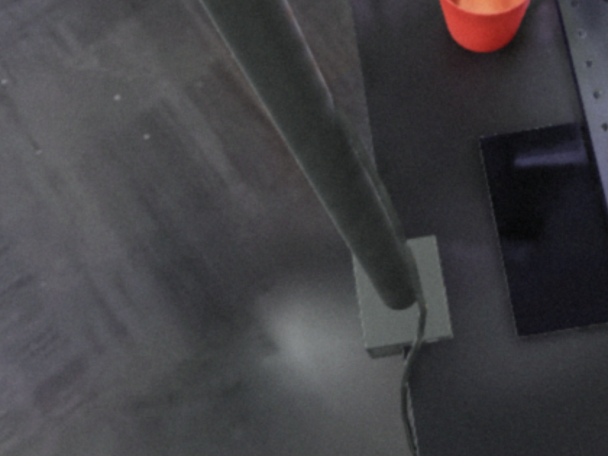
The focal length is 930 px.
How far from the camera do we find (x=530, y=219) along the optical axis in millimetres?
644

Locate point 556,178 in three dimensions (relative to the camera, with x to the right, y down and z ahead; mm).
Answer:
(179, -34, 648)

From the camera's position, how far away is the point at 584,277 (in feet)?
2.062

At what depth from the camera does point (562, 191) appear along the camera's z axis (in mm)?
645

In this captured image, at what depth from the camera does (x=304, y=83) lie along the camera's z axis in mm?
387

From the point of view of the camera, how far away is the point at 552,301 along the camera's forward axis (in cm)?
62.8

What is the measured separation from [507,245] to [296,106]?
29.2cm

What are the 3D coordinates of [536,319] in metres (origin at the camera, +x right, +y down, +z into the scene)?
(0.157, 0.061, 0.627)

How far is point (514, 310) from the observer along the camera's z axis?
63.1 cm

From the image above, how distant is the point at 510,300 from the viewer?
634mm

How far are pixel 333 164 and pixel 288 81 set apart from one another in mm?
76

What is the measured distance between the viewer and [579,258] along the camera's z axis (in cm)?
63.2

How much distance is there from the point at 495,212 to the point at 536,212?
2.8 centimetres

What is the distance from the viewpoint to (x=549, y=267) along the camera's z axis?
2.079 ft

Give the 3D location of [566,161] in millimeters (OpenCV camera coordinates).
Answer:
(188, -47, 650)
